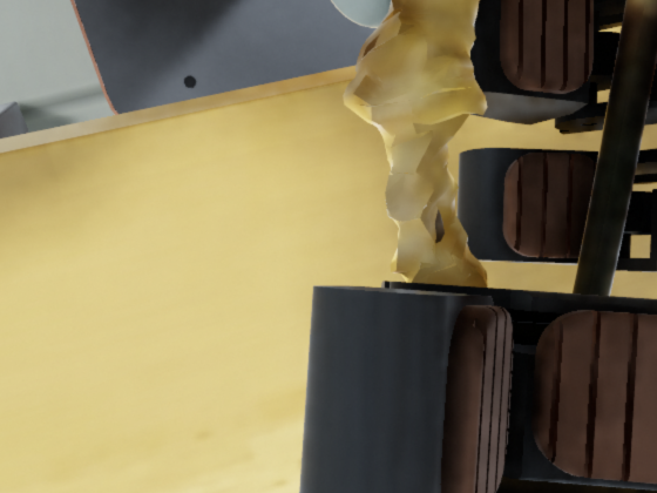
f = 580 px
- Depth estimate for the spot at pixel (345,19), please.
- 61.0 cm.
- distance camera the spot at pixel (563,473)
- 6.4 cm.
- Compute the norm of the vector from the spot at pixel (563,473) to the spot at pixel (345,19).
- 60.4 cm.
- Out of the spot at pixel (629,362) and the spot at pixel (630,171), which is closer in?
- The spot at pixel (629,362).
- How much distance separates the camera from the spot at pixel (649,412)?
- 6.2 cm.
